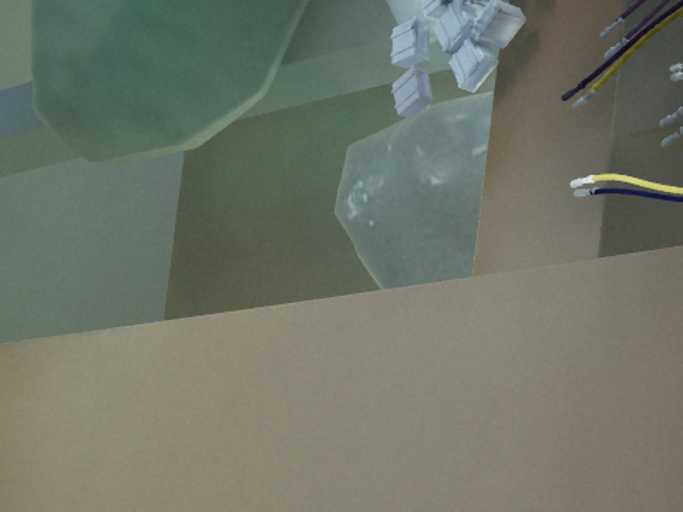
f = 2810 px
how far away is the spot at pixel column 645, row 194 from the camera in this shot
Measure in centimeters. Reply in plain English. -> It's about 61.6 cm away.
What's the depth of the spot at pixel column 471, row 4 in this frame? Measure in centimeters. Reply in plain English. -> I'd estimate 67.1 cm.
What is the depth value of the spot at pixel column 434, row 6? Measure in centimeters. Reply in plain English. -> It's about 69.0 cm away.
From this vantage point, how far off is the loose white housing at column 494, row 30? Measure in centimeters. Reply in plain English. -> Somewhere near 66.6 cm.
Along the viewing direction, how far away is the spot at pixel column 589, row 90? Measure in centimeters. Reply in plain English. -> Estimated at 63.9 cm.
Depth to the spot at pixel column 623, row 178, please. Measure in centimeters. Reply in plain English. -> Approximately 62.3 cm.
